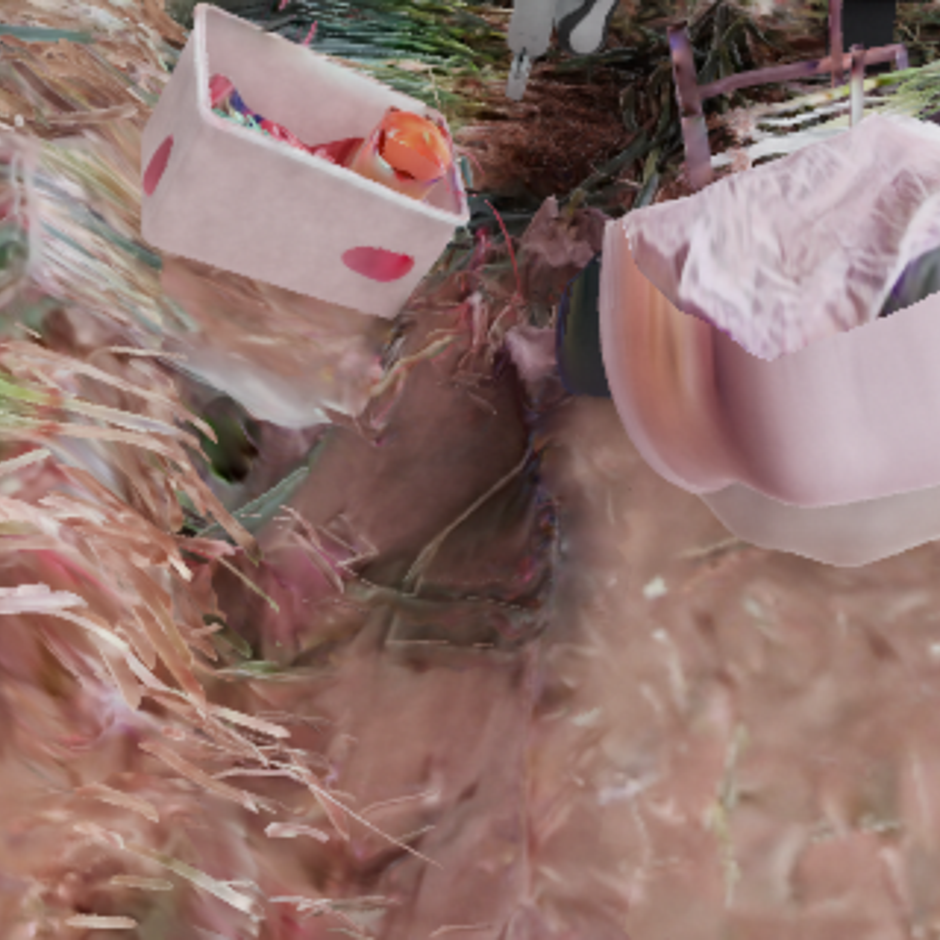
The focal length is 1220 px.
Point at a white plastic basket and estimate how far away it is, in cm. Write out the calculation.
Pixel: (265, 192)
Edges: (153, 113), (449, 237)
Size in pixels = sqrt((449 - 153)**2 + (237 - 113)**2) = 321 px
Actual size ~ 58.0 cm
Depth = focal length * actual size / size in pixels = 1220 * 58.0 / 321 = 220.4 cm
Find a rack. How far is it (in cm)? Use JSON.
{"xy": [694, 165], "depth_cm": 224.3}
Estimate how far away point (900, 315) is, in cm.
162.7
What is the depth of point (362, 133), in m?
2.435
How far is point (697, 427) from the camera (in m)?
1.720
